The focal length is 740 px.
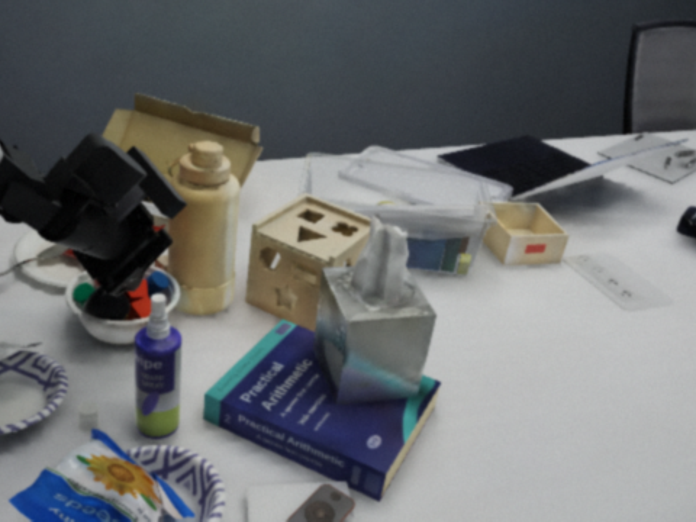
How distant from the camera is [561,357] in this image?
1.13 m

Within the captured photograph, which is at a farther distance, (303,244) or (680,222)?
(680,222)

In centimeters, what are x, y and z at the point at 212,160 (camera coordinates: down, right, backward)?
(-13.3, -18.0, -97.8)

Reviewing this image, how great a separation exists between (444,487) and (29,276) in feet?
2.20

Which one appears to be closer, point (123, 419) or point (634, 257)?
point (123, 419)

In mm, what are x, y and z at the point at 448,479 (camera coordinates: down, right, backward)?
(259, 119, -884)

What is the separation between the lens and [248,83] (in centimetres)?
269.3

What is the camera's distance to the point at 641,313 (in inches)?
50.02

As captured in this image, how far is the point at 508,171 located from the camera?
1.70 meters

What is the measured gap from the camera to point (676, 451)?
0.98m

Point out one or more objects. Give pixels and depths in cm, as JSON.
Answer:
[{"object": "white rectangular slab", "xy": [282, 495], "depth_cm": 81.1}, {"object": "silver tissue box", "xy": [361, 345], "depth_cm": 86.2}, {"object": "black laptop", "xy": [558, 167], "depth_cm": 176.1}, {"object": "blue book", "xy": [273, 418], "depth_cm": 86.9}]

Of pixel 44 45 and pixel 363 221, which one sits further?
pixel 44 45

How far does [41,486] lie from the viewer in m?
0.67

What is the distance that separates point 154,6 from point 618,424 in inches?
79.48

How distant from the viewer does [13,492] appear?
0.78 m

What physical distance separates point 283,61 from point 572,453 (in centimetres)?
207.1

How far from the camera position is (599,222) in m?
1.56

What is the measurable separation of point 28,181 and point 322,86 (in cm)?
219.6
